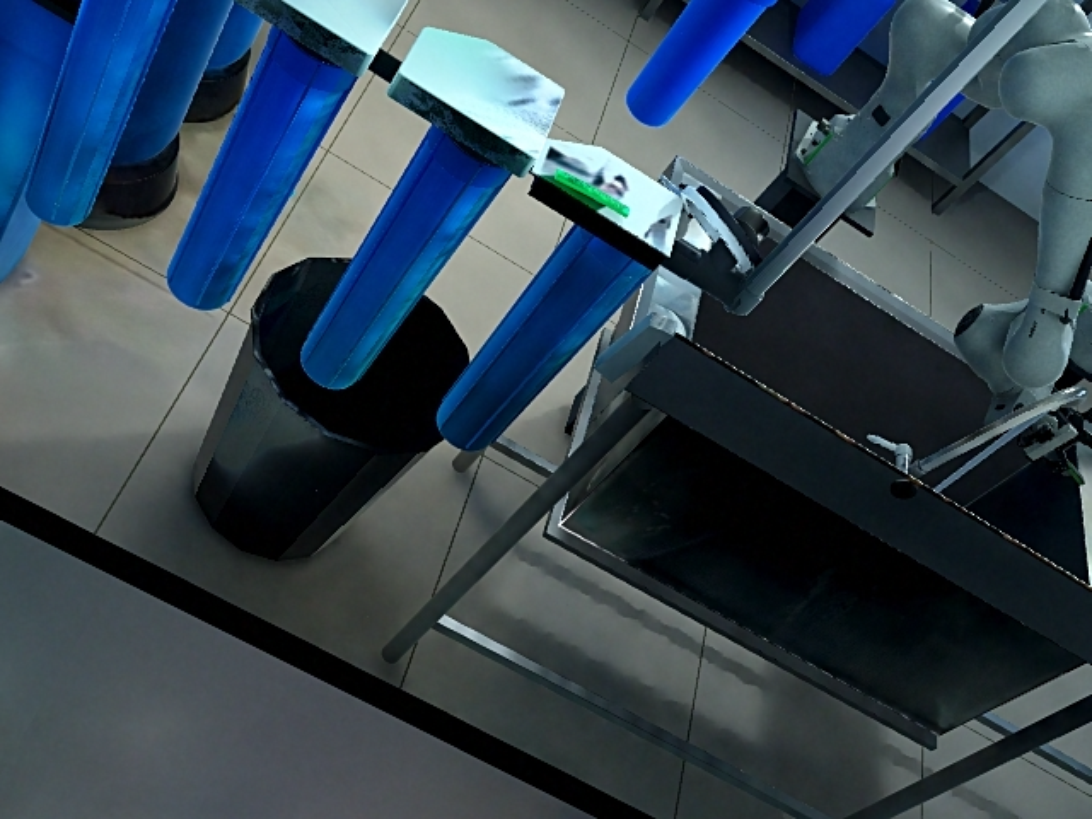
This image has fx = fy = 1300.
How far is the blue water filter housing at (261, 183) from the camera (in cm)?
166.5
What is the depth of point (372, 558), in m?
2.562
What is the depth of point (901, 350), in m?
2.343
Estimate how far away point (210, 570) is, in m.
2.370
